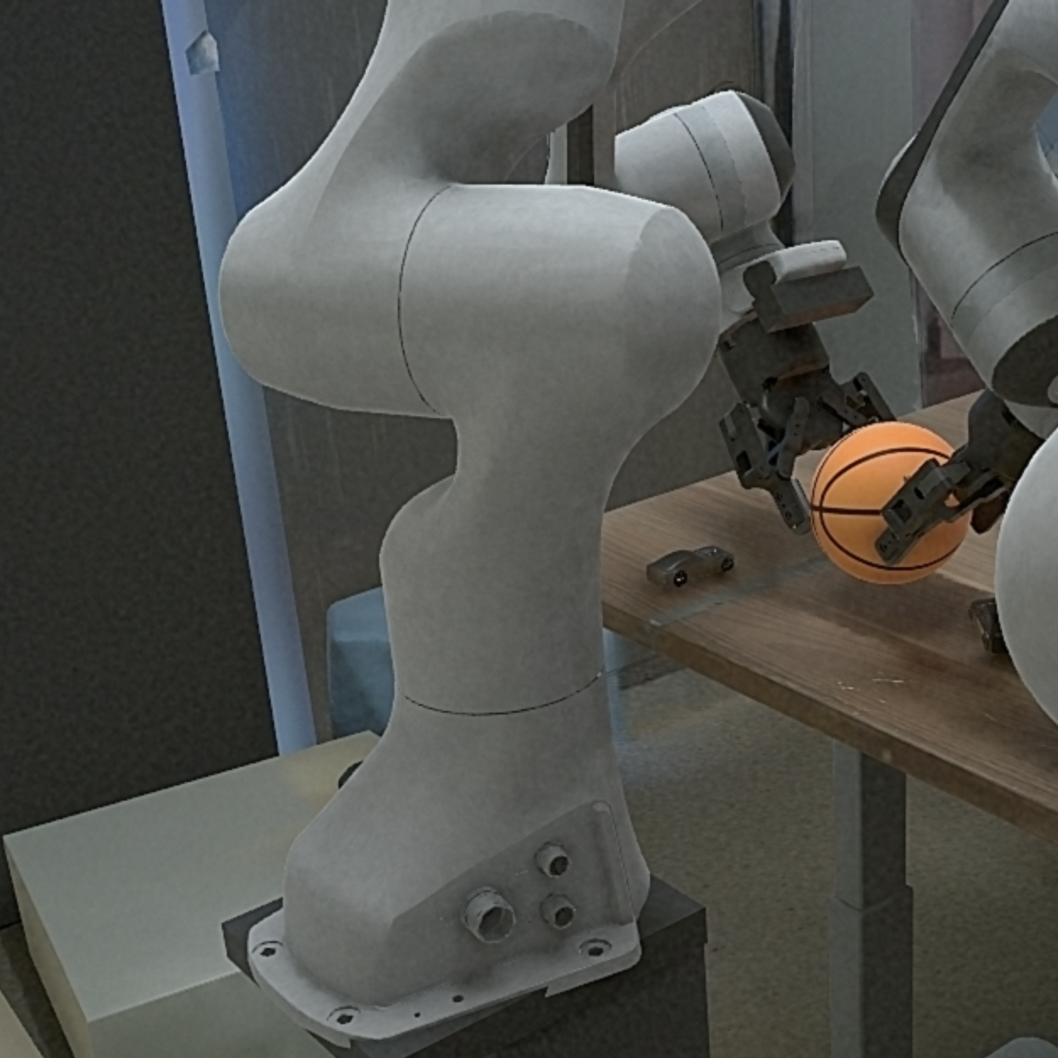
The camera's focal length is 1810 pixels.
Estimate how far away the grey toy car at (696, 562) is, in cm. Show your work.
Physical span ≈ 7.5 cm
Opposite edges: (646, 579), (731, 551)
Span in the image = √((731 - 646)² + (579 - 551)²) = 89 px
Depth = focal length · physical span / span in the image = 1810 · 7.5 / 89 = 152.5 cm
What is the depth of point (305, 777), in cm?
260.0
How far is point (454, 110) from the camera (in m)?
0.84
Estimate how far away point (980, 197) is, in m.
1.02
